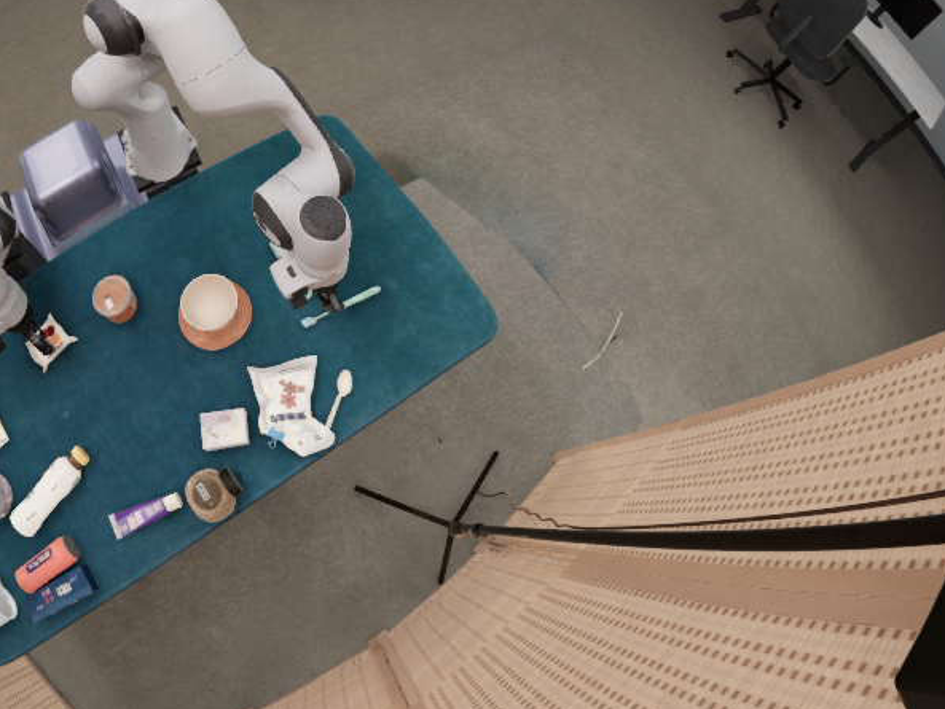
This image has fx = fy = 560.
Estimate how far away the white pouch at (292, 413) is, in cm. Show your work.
Physical size: about 19.0 cm
Edge pixels: (283, 363), (301, 455)
Apparent size = sqrt((301 - 283)^2 + (455 - 363)^2) = 94 px
Depth = focal length * physical size / apparent size = 560 * 19.0 / 94 = 113.2 cm
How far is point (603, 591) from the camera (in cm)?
89.0
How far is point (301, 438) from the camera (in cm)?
104.9
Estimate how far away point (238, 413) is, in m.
1.024
